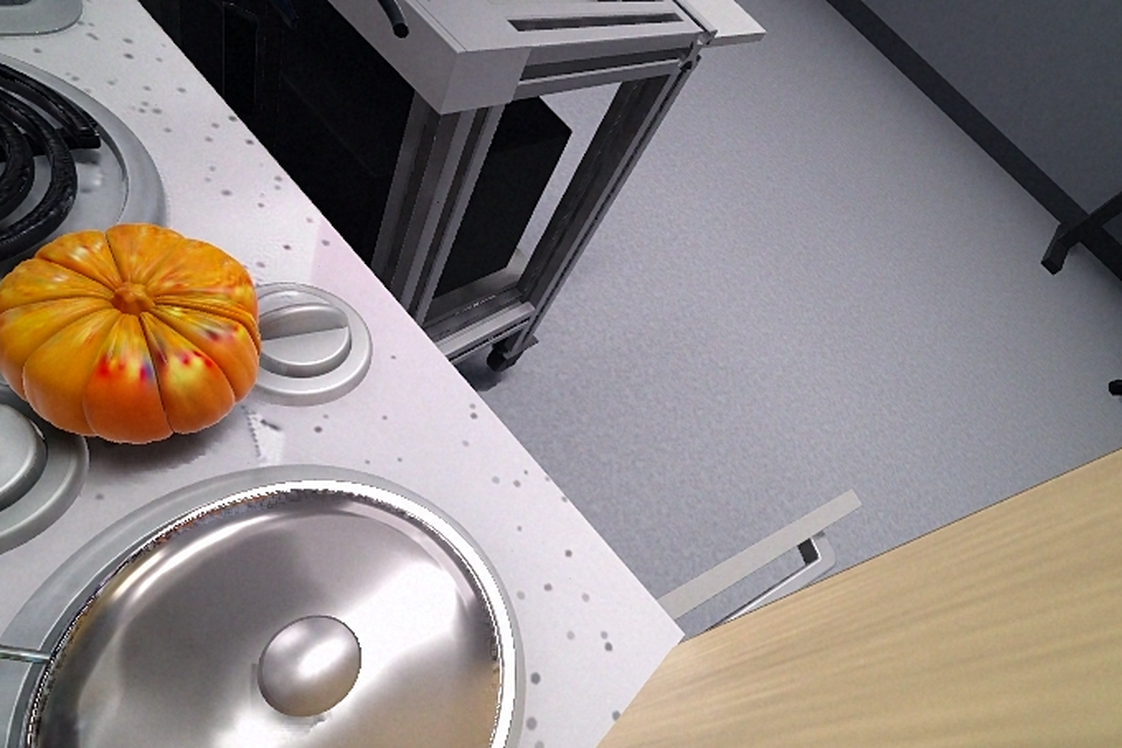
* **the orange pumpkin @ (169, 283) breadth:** 1.3 inches
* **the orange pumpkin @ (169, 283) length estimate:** 2.3 inches
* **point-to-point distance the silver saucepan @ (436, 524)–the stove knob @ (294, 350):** 3.8 inches
